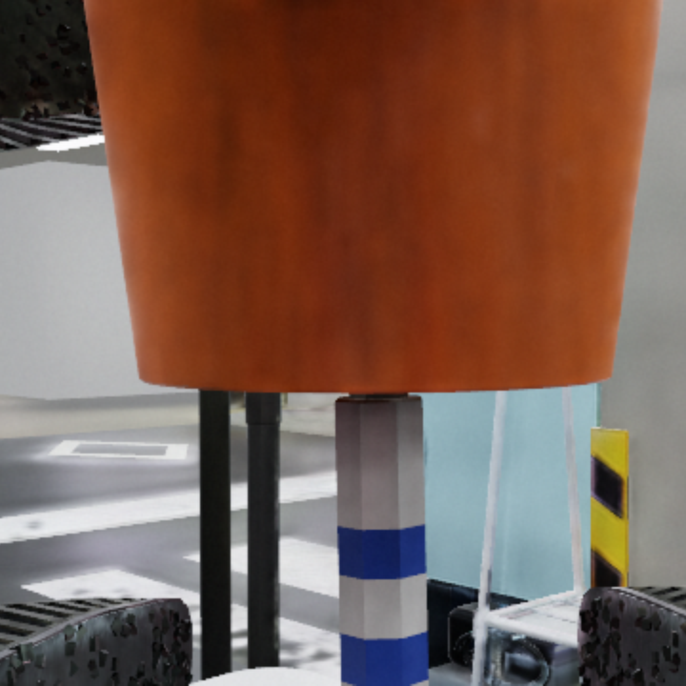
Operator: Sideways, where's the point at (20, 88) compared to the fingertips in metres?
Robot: Probably 0.043 metres left.
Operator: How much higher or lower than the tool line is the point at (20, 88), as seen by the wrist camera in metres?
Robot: Nudge it 0.061 metres up.
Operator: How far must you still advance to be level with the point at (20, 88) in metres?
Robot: 0.020 metres in the pointing direction.
